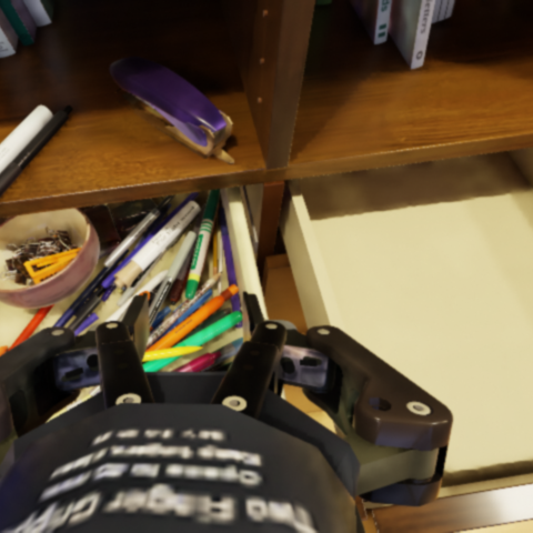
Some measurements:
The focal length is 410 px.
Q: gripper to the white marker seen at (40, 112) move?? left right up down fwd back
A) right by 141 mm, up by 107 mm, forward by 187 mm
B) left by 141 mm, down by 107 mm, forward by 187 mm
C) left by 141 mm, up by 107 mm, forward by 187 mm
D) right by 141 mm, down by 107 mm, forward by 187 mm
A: C
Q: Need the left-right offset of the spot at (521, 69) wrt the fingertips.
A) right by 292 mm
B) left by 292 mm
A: A
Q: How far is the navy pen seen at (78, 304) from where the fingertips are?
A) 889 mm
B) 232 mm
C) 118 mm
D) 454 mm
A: B
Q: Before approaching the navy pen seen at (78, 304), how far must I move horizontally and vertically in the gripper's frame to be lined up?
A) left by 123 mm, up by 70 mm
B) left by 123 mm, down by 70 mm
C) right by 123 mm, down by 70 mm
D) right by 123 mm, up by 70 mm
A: B
